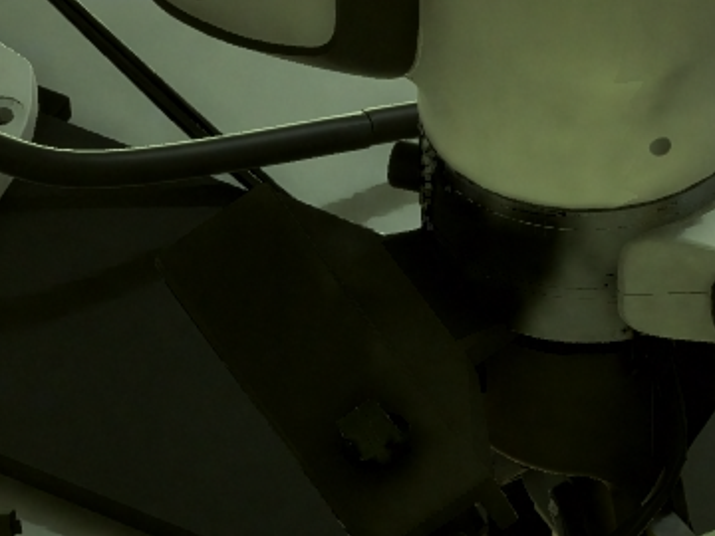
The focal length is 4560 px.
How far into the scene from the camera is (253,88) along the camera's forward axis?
1632mm

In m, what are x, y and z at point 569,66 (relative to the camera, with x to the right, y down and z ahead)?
(0.052, -0.050, 1.121)

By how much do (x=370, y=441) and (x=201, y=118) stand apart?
17.26 inches

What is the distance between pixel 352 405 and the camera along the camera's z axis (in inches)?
46.05

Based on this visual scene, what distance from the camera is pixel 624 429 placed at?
1210mm

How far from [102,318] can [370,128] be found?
116mm

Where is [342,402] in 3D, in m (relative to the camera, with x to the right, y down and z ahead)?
(-0.004, 0.034, 1.172)

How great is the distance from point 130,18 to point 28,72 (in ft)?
0.204

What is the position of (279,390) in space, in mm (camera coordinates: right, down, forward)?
(-20, 32, 1183)

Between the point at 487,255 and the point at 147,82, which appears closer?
the point at 487,255

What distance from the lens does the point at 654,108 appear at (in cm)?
113.8

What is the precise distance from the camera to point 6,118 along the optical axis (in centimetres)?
160.4

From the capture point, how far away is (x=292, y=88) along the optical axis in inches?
64.24

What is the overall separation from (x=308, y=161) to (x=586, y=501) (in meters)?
0.379

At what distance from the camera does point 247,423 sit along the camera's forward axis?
151.2 cm

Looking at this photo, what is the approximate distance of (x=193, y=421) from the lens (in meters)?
1.513

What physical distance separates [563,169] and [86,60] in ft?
1.714

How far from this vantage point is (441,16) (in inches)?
44.64

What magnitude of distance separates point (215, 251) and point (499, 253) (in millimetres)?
89

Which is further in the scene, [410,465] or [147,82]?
[147,82]
